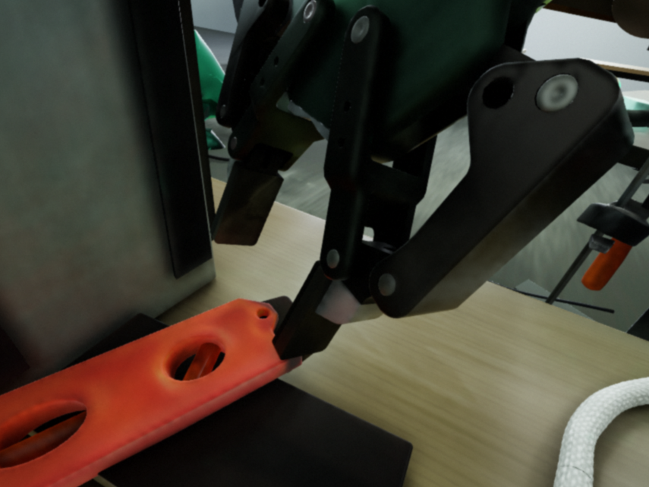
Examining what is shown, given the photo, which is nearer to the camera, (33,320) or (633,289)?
(33,320)

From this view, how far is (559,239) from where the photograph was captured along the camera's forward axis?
5.259ft

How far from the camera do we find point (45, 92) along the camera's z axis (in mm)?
122

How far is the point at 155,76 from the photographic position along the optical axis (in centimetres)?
14.7

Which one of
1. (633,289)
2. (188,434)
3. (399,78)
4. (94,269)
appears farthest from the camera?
(633,289)

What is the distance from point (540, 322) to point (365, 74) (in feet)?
0.738

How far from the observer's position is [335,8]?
10.0 centimetres

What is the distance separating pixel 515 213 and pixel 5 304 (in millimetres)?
177

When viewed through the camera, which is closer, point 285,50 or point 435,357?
point 285,50

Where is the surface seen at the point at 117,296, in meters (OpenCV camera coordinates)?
(-0.105, 0.028, 0.174)

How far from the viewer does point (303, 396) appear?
0.153 m

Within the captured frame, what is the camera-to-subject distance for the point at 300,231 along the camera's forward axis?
0.975 ft

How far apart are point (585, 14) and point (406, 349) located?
18.0 centimetres

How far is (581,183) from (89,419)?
0.551 feet

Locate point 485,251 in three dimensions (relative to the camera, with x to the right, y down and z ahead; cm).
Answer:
(3.4, 0.2, 6.9)

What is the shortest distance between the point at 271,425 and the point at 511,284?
1364 millimetres

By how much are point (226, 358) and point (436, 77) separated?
5.07 inches

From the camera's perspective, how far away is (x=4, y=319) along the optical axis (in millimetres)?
136

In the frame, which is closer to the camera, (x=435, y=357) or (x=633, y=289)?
(x=435, y=357)

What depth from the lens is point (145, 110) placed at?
0.502ft

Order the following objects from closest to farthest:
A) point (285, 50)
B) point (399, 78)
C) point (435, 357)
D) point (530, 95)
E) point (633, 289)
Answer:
point (530, 95) → point (399, 78) → point (285, 50) → point (435, 357) → point (633, 289)

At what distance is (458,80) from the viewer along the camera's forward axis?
0.074m

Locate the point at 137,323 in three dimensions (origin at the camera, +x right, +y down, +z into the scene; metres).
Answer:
(-0.098, 0.043, 0.180)
